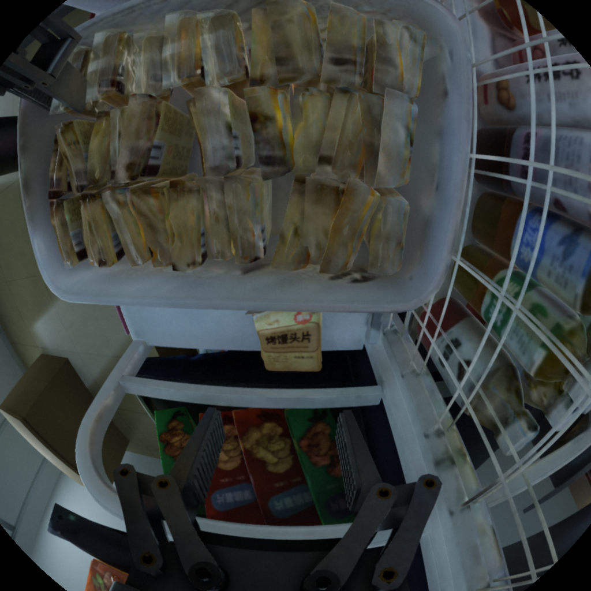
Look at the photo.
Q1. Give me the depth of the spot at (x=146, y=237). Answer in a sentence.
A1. The depth is 0.147m.

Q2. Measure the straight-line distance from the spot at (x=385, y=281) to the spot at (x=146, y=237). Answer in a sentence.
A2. My estimate is 0.167m.

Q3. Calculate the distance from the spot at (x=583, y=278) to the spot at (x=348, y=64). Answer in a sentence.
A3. That's roughly 0.185m.

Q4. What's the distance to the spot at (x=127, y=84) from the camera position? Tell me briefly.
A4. Depth: 0.110m.

